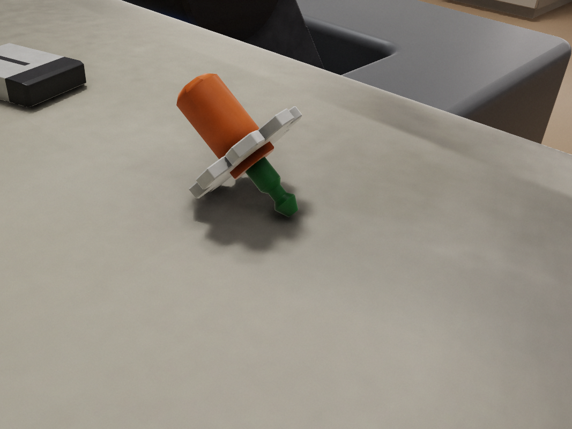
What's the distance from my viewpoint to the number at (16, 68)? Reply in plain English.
It's 19.5 centimetres away.
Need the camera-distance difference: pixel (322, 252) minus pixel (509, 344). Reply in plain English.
Roughly 2.1 centimetres farther from the camera.
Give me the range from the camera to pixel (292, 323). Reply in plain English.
It's about 11.4 centimetres away.
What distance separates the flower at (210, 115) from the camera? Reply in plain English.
That's 13.7 centimetres.
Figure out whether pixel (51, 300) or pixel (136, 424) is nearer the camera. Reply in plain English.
pixel (136, 424)
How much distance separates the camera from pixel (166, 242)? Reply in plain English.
I'd say 13.4 centimetres.
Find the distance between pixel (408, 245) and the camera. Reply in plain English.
Roughly 13.8 centimetres from the viewpoint.
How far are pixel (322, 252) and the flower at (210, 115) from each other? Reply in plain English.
I'd say 4.0 centimetres.
